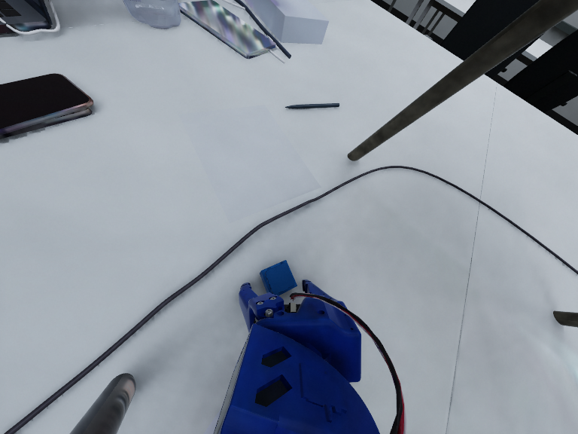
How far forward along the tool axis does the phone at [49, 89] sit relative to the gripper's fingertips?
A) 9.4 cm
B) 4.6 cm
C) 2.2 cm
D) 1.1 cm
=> B) 4.6 cm
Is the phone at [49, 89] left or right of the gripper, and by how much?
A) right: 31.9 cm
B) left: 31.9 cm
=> B) left: 31.9 cm
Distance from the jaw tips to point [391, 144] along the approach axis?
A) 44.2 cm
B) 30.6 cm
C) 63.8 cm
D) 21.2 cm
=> D) 21.2 cm
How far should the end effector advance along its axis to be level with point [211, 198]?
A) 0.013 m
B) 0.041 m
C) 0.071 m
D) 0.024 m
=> B) 0.041 m
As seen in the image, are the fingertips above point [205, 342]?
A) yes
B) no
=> A) yes
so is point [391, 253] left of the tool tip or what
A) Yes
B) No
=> B) No
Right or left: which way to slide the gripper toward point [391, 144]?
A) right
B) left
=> A) right
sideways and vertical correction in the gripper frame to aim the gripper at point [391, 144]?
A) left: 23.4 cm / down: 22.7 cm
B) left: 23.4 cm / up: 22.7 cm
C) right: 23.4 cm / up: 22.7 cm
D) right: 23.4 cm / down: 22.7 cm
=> C) right: 23.4 cm / up: 22.7 cm
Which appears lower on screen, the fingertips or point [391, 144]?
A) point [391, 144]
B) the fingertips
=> B) the fingertips
